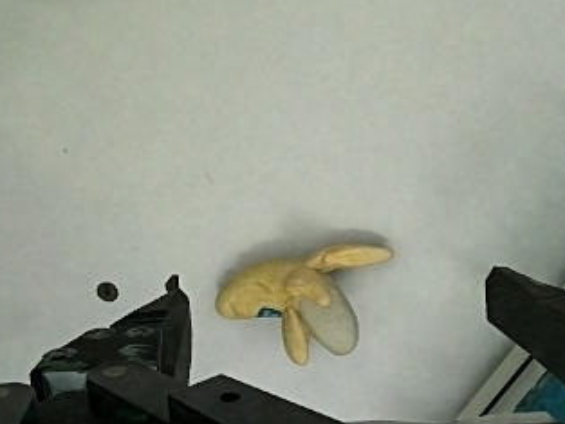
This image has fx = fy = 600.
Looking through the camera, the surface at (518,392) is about 45 centimetres away.
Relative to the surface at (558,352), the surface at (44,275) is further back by 35 centimetres.
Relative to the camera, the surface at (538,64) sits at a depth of 43 centimetres.
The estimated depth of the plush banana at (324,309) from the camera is 43 centimetres.
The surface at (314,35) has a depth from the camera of 43 centimetres.
